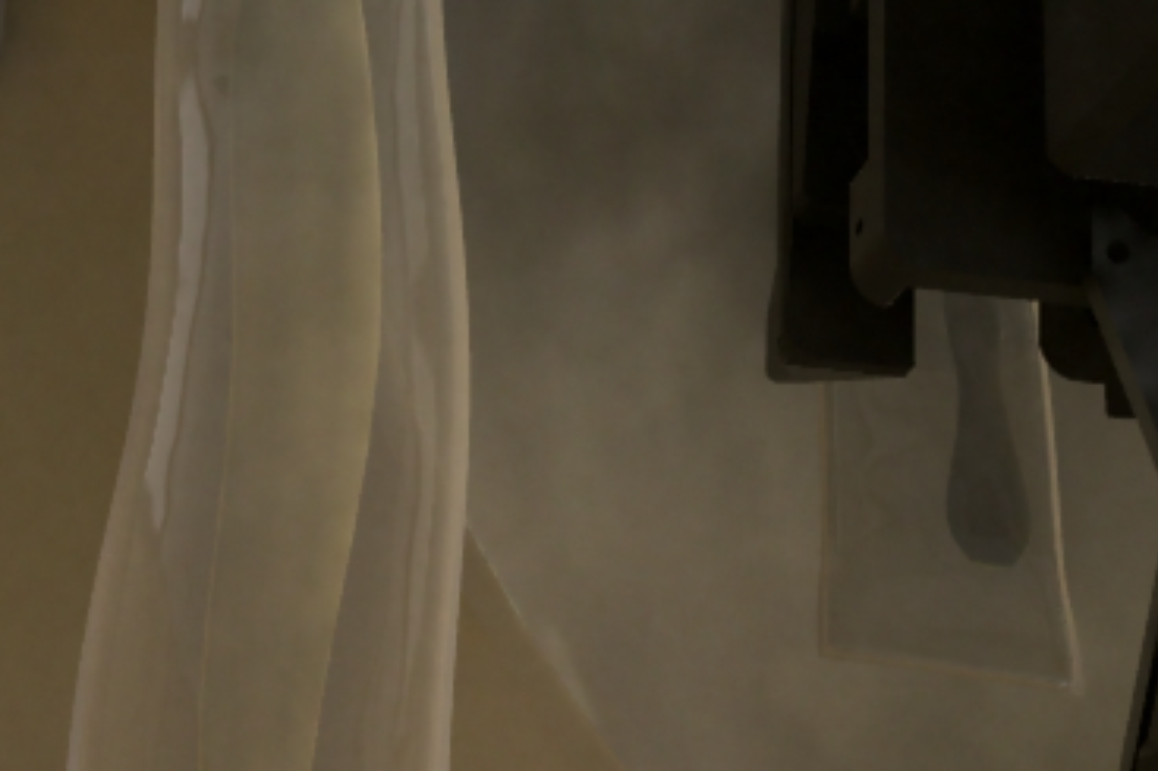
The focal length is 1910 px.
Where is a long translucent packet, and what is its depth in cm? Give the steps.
Location: (265, 643)
Edge pixels: (85, 626), (455, 633)
Size in pixels = sqrt((455 - 85)^2 + (633 - 626)^2) = 370 px
True size: about 3.0 cm
Depth = focal length * true size / size in pixels = 1910 * 3.0 / 370 = 15.5 cm
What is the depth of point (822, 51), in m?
0.289
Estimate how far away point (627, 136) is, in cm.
38.2
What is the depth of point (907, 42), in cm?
26.5
